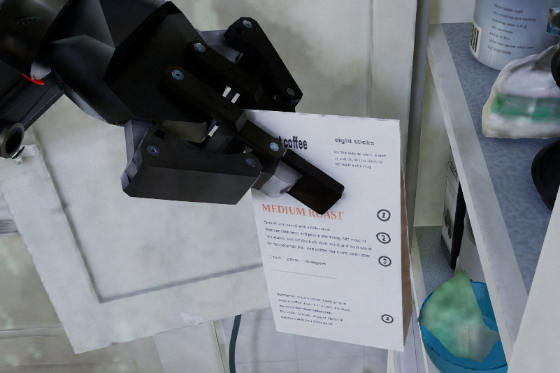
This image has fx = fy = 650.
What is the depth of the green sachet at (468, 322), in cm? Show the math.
Real size ≈ 8.8 cm
Edge pixels: (435, 289), (492, 345)
Size in pixels = √((492 − 435)² + (345 − 289)²) = 80 px
Depth = focal length × real size ÷ size in pixels = 650 × 8.8 ÷ 80 = 71.5 cm
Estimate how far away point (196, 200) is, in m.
0.307
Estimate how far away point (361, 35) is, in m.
0.608
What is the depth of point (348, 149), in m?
0.325
